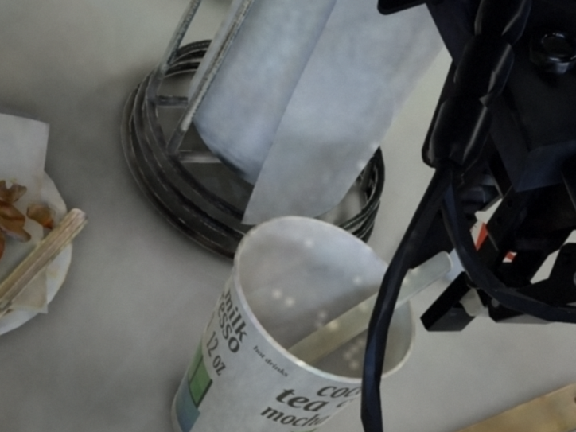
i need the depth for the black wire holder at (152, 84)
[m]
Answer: 0.667
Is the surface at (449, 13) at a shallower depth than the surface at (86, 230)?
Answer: yes
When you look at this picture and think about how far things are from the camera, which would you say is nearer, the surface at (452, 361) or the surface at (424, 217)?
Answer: surface at (424, 217)
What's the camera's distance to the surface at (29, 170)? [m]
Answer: 0.621
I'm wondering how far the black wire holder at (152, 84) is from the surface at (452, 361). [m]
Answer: 0.236
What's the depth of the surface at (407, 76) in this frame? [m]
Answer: 0.606
